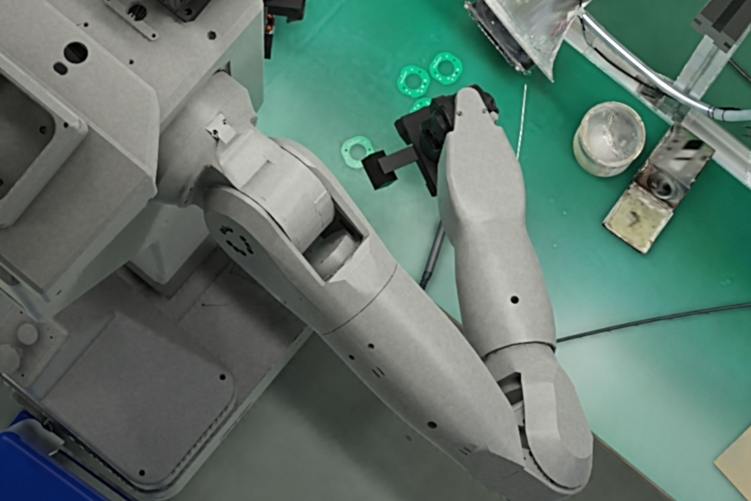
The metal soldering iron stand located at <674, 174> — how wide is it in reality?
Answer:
0.2 ft
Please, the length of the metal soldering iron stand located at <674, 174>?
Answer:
0.3 ft
